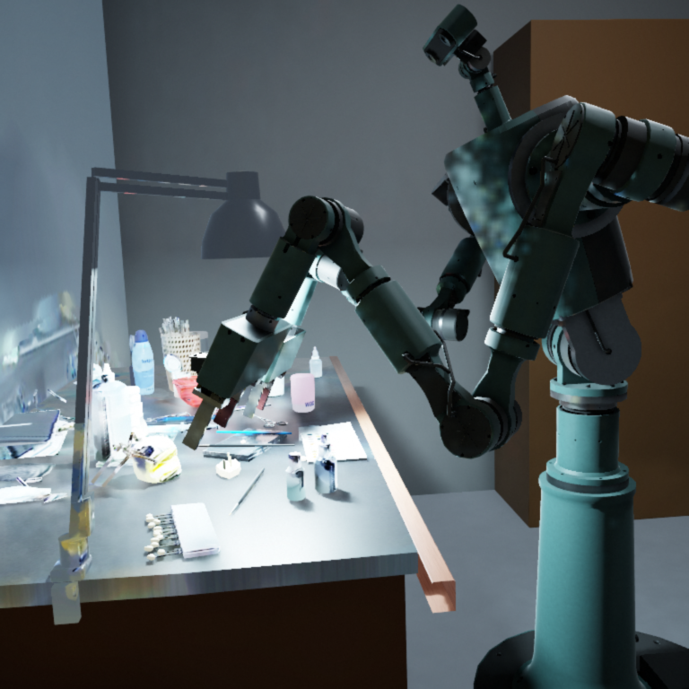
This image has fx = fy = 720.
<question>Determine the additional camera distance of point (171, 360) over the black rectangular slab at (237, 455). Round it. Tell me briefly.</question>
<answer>Around 0.5 m, I think.</answer>
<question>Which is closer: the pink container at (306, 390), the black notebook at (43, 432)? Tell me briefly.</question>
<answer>The black notebook.</answer>
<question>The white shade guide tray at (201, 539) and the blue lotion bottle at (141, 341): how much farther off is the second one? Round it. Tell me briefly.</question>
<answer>0.8 m behind.</answer>
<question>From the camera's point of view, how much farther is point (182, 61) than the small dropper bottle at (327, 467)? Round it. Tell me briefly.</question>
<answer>It's 1.7 m deeper.</answer>
